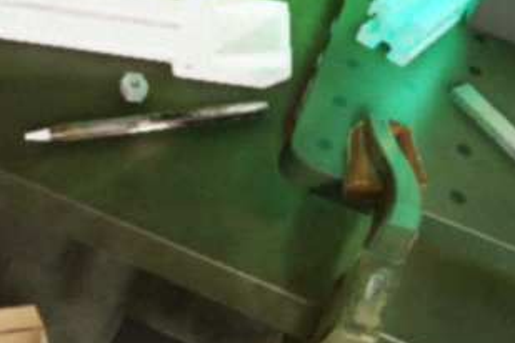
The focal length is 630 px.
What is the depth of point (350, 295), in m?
0.169
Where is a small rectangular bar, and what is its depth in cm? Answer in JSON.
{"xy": [494, 129], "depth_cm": 24.8}
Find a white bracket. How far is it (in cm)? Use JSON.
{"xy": [254, 49], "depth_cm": 27.6}
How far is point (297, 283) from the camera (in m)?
0.210
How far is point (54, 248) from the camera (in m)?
1.057
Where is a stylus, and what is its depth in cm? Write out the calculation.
Position in the image: (130, 127)
Edge pixels: (25, 137), (267, 107)
Size in pixels = √((267 - 25)² + (137 - 107)²) = 244 px
True size ≈ 9.4 cm
Depth = focal length × true size / size in pixels = 630 × 9.4 / 244 = 24.3 cm
